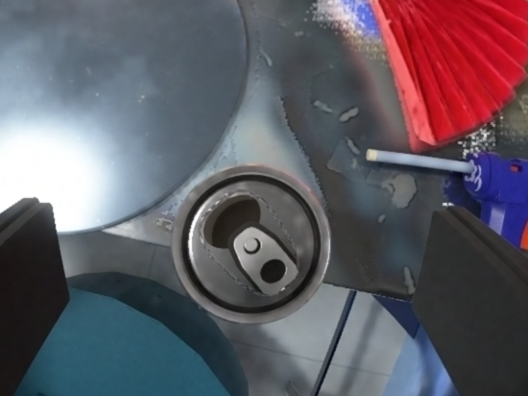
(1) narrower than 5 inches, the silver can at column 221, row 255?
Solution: yes
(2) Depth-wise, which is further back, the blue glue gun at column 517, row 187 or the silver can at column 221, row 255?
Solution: the blue glue gun
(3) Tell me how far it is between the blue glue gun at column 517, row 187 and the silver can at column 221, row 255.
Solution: 8.4 inches
